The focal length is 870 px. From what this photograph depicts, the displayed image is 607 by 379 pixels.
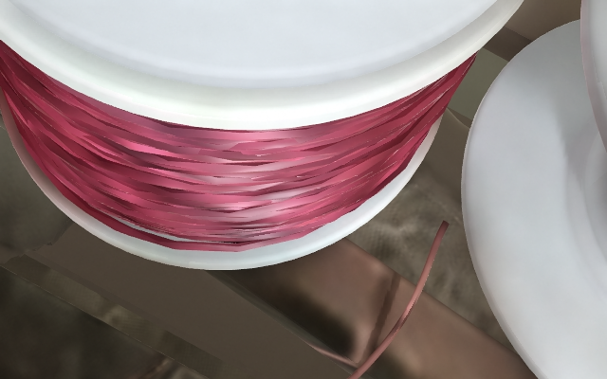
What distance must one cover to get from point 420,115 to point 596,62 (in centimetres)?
4.9

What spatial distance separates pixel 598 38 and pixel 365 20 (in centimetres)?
4.7

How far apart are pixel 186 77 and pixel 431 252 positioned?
4.31 inches

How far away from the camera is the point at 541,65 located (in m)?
0.27

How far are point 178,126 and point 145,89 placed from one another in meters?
0.01

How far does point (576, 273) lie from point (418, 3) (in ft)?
0.38

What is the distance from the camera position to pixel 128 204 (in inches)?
8.81

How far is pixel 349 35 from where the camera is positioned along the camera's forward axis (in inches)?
6.29

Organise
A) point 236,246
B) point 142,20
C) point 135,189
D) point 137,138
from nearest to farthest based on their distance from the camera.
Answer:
point 142,20, point 137,138, point 135,189, point 236,246

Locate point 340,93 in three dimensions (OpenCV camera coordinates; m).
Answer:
(0.007, -0.018, 0.164)

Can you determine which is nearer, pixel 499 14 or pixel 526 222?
pixel 499 14

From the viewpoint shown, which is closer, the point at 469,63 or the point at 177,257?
the point at 469,63

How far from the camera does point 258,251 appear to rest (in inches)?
9.71

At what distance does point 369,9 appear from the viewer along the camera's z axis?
161 mm

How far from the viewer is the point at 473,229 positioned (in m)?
0.25

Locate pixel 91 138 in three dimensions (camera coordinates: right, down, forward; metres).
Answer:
(-0.048, -0.011, 0.196)

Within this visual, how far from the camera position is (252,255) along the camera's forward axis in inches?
9.70

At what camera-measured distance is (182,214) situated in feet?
0.71

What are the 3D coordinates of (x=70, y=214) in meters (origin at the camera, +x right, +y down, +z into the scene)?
(-0.066, 0.007, 0.248)

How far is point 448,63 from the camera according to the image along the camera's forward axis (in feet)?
0.56

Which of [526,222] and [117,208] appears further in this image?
[526,222]

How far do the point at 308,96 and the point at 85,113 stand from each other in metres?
0.05

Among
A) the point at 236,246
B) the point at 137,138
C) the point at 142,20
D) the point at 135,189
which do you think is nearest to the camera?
the point at 142,20
